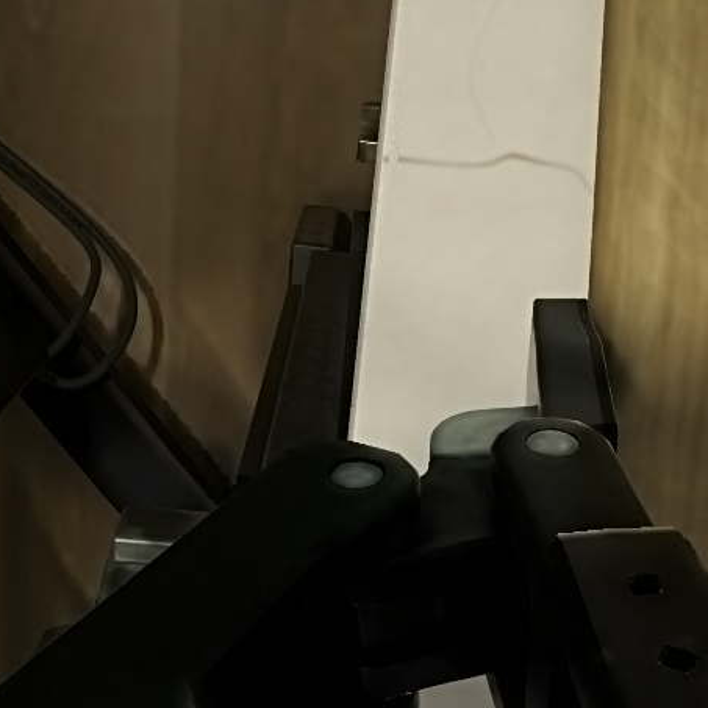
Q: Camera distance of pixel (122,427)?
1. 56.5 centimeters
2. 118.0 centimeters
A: 2
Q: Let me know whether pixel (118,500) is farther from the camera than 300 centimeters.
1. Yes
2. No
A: 2
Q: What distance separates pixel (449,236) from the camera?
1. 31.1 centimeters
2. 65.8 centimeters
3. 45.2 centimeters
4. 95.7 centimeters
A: 1
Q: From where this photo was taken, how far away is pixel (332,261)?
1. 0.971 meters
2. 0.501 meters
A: 1
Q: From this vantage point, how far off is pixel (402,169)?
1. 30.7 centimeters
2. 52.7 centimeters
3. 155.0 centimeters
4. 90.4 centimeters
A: 1
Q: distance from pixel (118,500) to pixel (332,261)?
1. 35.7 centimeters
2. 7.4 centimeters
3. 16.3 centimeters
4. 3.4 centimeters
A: 1
